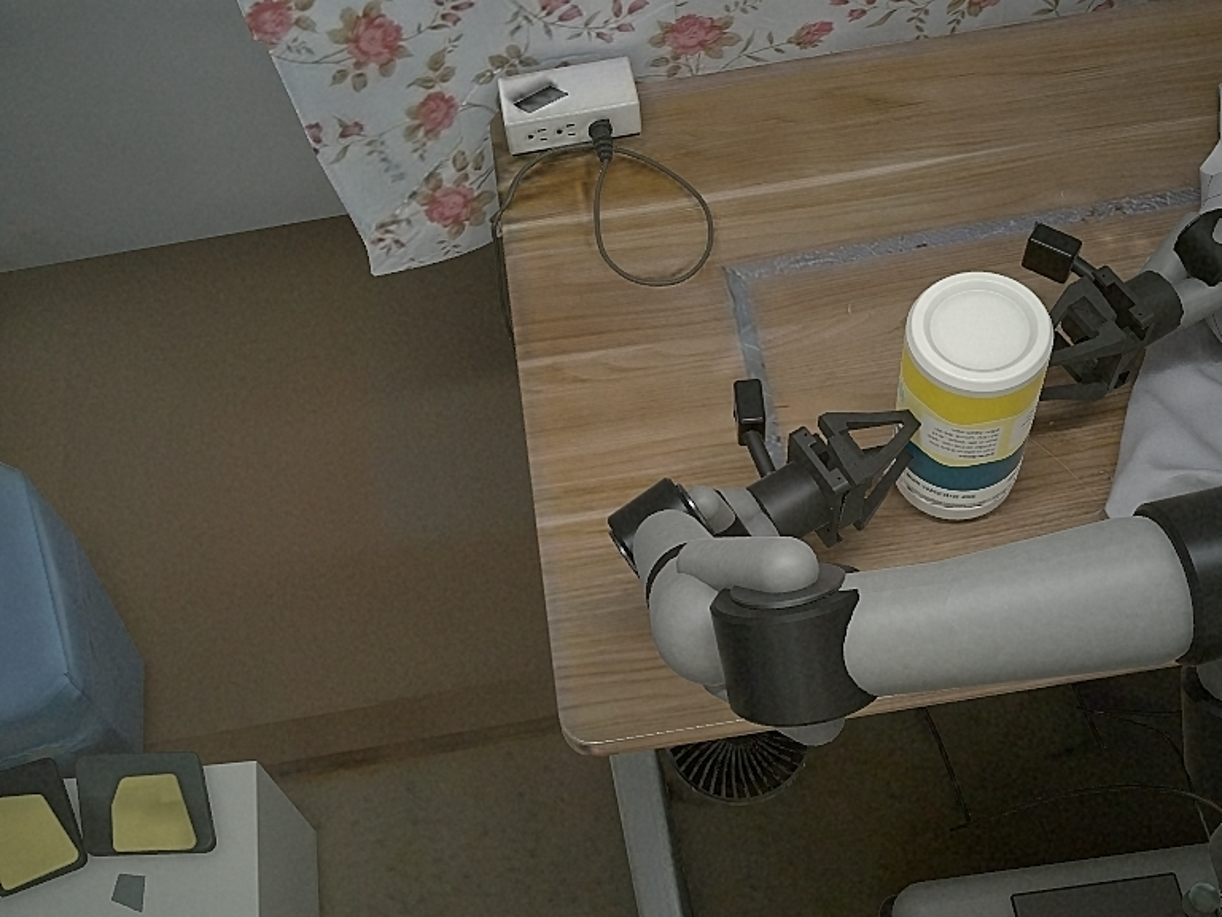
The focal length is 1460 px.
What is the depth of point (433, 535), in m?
2.299
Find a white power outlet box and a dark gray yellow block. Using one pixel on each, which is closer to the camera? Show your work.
White power outlet box: pixel (575, 89), depth ≈ 150.6 cm
Dark gray yellow block: pixel (126, 819), depth ≈ 175.7 cm
Compare the depths: 150.6 < 175.7
Closer: white power outlet box
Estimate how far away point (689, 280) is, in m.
1.426
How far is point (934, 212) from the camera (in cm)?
144.6
